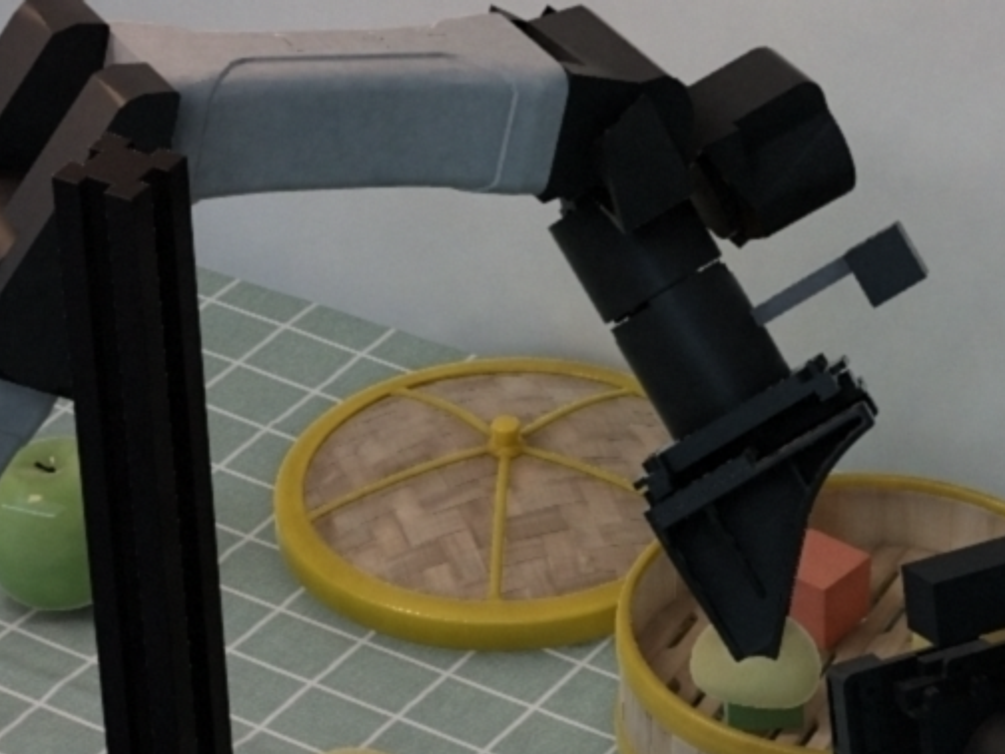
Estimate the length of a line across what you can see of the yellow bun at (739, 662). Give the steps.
True span ~ 5.4 cm
Edges: (689, 662), (821, 662)
Span in pixels = 821 - 689 = 132 px
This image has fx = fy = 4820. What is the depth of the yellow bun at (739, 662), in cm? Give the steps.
Depth = focal length * true span / span in pixels = 4820 * 5.4 / 132 = 197.2 cm
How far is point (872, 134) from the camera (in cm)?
220.9
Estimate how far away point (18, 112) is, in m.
1.817
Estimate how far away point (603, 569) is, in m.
2.223
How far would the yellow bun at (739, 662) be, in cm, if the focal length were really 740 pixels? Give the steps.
Depth = focal length * true span / span in pixels = 740 * 5.4 / 132 = 30.3 cm
